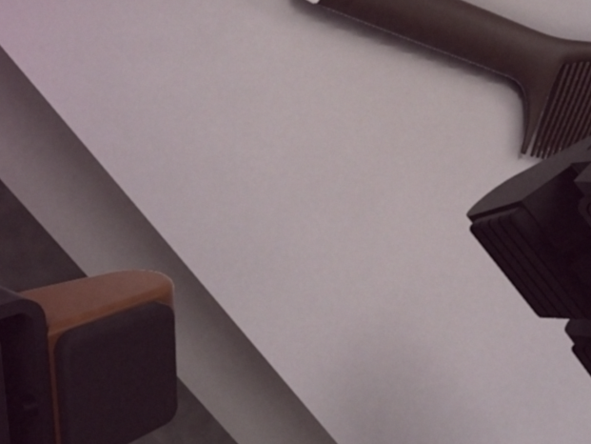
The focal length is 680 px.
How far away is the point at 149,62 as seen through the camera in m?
0.220

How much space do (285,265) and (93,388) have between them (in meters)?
0.142

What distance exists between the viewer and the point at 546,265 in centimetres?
10.6

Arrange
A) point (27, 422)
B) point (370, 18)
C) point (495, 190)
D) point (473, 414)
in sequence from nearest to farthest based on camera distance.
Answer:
point (27, 422)
point (495, 190)
point (370, 18)
point (473, 414)

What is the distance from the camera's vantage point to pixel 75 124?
8.45 inches

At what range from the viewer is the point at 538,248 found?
10.4 cm

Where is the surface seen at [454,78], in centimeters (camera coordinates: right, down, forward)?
(6.0, -5.4, 25.6)

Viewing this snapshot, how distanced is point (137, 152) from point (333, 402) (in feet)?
0.381

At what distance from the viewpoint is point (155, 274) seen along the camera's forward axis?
0.124m

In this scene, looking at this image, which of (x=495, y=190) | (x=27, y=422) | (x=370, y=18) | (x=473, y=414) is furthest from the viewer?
(x=473, y=414)

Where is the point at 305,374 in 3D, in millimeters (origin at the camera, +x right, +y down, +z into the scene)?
(3, 56, 250)

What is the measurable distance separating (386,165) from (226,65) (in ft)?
0.225

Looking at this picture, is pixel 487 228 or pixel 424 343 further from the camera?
pixel 424 343

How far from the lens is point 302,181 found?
241 mm

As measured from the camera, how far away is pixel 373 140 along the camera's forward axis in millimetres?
248

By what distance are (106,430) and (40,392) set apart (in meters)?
0.013

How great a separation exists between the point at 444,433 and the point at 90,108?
0.183m

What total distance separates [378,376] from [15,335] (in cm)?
18.0

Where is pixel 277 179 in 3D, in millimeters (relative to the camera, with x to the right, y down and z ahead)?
(-6, -15, 238)

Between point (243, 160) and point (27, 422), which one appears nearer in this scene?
point (27, 422)

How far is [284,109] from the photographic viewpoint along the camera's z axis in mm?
236

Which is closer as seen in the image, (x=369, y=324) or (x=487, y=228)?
(x=487, y=228)

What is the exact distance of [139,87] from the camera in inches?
8.65
